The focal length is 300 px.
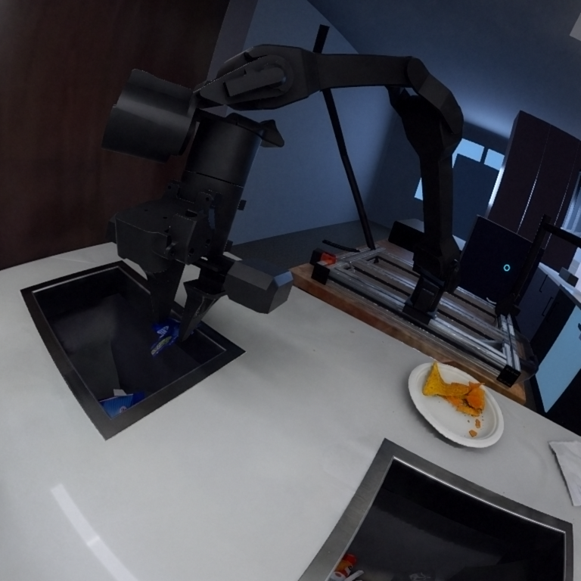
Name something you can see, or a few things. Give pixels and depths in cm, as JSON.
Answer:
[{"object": "blue candy wrapper", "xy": [169, 335], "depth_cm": 27.4}, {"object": "white plate", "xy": [453, 425], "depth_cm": 29.4}, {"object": "orange chips", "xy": [436, 379], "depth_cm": 34.8}]

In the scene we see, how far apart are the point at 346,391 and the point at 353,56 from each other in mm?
352

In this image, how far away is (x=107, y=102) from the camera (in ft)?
1.184

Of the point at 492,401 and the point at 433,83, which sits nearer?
the point at 433,83

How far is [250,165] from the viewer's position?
0.233m

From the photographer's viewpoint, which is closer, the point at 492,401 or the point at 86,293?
the point at 492,401

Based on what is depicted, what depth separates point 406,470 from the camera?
0.789 feet

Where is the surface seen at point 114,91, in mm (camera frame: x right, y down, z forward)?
(-295, -335, 359)

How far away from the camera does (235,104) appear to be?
21.6cm

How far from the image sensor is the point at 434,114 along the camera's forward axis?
0.291m

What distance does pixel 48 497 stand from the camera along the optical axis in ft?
0.412

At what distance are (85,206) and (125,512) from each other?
0.480 meters

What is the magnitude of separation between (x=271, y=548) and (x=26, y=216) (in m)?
0.537

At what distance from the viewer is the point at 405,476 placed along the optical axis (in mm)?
243

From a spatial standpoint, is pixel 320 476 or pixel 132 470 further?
pixel 320 476

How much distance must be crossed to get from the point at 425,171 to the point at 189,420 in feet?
1.413

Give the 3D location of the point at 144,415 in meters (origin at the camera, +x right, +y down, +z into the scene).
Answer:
(-0.128, 0.110, 0.224)

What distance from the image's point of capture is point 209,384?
0.281m
